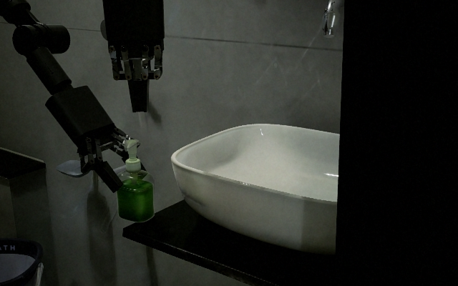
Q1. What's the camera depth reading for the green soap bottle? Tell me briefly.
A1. It's about 1.053 m away.

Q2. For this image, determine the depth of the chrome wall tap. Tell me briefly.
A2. That's 1.075 m.

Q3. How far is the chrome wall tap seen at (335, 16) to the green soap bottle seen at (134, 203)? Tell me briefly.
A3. About 0.498 m.

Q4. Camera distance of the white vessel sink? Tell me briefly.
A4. It's about 1.263 m away.

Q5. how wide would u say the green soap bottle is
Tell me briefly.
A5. Around 0.070 m across.

